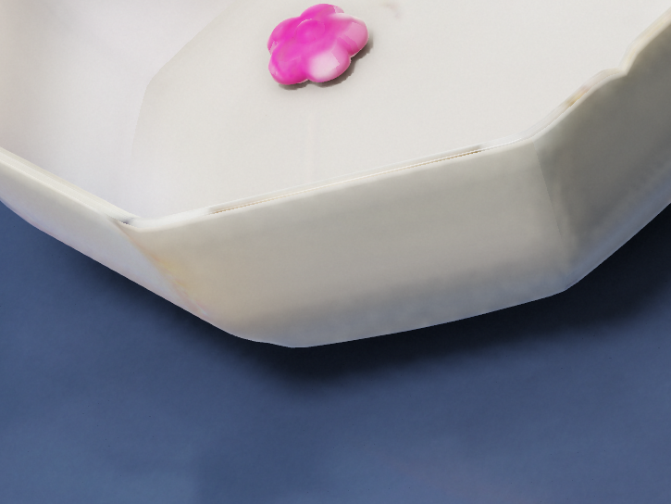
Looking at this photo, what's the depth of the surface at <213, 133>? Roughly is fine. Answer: 91 centimeters.
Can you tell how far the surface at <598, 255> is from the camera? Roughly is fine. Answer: 81 centimeters.
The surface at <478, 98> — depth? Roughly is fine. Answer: 89 centimeters.
